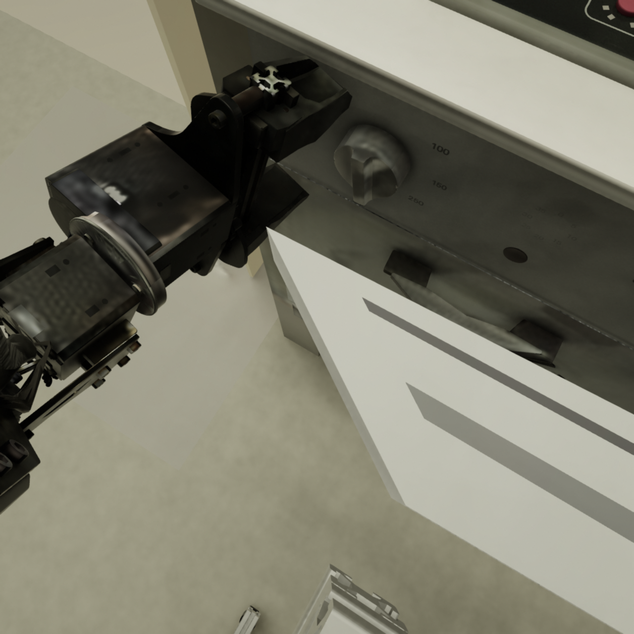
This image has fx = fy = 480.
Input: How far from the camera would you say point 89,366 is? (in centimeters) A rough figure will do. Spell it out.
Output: Eighteen centimetres.
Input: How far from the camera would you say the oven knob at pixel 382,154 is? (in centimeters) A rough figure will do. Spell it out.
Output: Twenty-three centimetres.
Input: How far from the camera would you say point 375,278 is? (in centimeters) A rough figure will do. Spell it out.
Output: Forty centimetres.
